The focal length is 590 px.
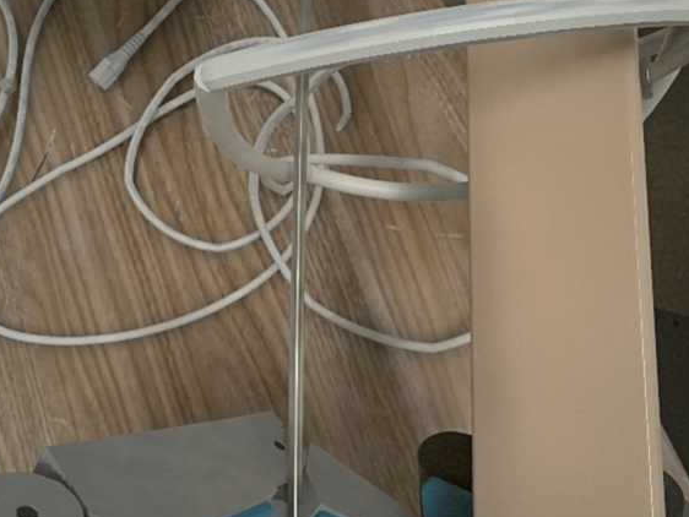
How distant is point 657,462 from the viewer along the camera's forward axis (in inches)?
3.29

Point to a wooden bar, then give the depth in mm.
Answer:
(555, 300), 94 mm

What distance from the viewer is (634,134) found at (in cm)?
9.2

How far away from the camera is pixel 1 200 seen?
374 millimetres

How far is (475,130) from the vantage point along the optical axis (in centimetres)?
10.5

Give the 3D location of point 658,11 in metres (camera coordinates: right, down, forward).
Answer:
(0.041, -0.032, 0.079)

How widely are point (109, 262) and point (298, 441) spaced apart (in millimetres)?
274

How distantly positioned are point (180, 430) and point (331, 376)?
0.713 feet

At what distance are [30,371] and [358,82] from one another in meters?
0.263

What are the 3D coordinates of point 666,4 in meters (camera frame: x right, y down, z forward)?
(0.042, -0.033, 0.079)

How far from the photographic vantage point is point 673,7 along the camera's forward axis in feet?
0.262

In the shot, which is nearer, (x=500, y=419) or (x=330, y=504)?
(x=500, y=419)

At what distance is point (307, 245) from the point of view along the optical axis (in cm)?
34.7

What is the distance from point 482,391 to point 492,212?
30 mm

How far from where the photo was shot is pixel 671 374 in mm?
774

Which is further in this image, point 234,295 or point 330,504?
point 234,295

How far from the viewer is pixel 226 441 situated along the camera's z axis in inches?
4.54

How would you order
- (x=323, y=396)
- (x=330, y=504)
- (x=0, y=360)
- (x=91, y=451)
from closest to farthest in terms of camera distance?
(x=91, y=451), (x=330, y=504), (x=323, y=396), (x=0, y=360)

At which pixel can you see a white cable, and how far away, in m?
(106, 75), 0.364 m
